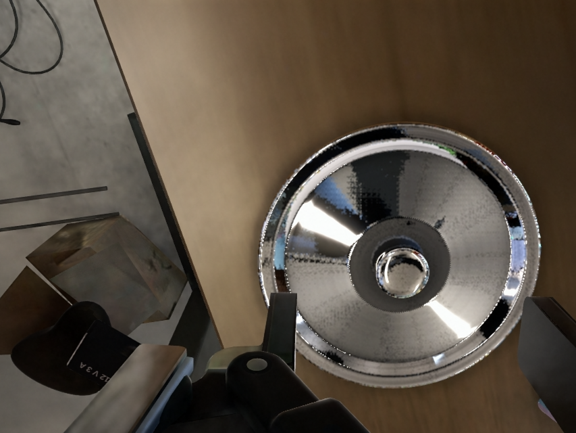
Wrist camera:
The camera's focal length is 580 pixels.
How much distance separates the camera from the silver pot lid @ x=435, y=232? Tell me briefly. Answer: Maybe 0.195 metres.
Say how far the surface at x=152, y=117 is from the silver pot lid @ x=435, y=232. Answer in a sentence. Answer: They're about 0.102 metres apart.
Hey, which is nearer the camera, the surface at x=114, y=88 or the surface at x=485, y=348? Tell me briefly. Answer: The surface at x=485, y=348, I think.
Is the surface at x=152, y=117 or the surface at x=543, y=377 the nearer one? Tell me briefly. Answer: the surface at x=543, y=377
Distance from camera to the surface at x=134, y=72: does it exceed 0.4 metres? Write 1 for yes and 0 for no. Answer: 0
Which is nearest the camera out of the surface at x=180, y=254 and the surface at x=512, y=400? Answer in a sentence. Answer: The surface at x=512, y=400 is closest.
